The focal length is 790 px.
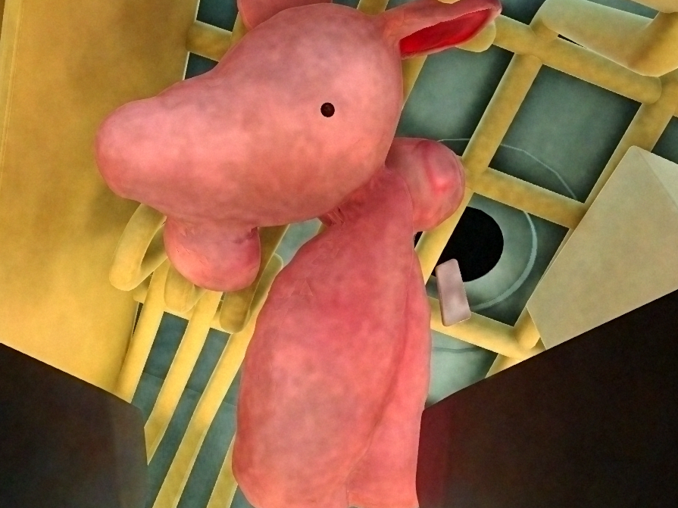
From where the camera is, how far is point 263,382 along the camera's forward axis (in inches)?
3.80

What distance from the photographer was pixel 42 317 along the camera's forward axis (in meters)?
0.12

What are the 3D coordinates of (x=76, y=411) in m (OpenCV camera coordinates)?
(-0.021, 0.013, 0.064)

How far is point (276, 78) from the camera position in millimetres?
90

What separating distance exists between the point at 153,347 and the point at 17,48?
0.10 m

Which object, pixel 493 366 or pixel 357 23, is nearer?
pixel 357 23

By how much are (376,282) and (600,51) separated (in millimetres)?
38

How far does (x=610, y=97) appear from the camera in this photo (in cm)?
14.3

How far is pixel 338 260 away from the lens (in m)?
0.10

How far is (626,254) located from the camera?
0.413 ft

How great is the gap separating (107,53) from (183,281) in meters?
0.03

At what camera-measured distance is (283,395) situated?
0.09m

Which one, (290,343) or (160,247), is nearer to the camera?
(290,343)

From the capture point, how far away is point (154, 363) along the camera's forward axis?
176 millimetres

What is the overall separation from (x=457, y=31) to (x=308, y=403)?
5.2 centimetres

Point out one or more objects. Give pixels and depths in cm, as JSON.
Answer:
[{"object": "pink toy animal", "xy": [342, 441], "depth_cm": 9.6}]

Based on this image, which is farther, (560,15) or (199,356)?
(199,356)

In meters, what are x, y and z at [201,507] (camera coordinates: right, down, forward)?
(-0.027, 0.049, 0.154)
